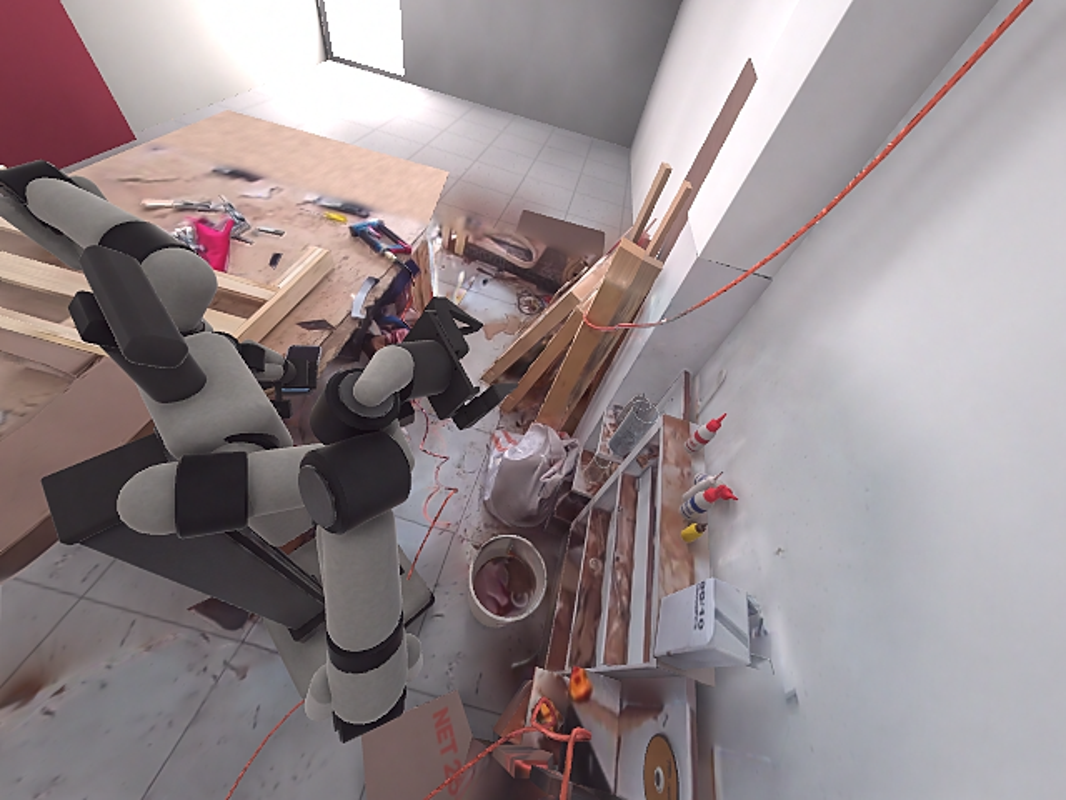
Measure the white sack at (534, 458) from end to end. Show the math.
Physical size ≈ 48.6 cm
Endpoints: (534, 422), (534, 526)
Size in pixels = 526 - 422 = 104 px
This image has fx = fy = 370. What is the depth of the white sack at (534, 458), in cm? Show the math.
Distance from the camera = focal length · physical size / size in pixels = 370 · 48.6 / 104 = 172.9 cm
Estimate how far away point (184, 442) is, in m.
0.437
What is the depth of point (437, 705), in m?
1.265
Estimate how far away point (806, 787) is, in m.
0.444
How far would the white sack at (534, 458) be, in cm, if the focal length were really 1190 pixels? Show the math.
Distance from the camera = focal length · physical size / size in pixels = 1190 · 48.6 / 104 = 556.1 cm
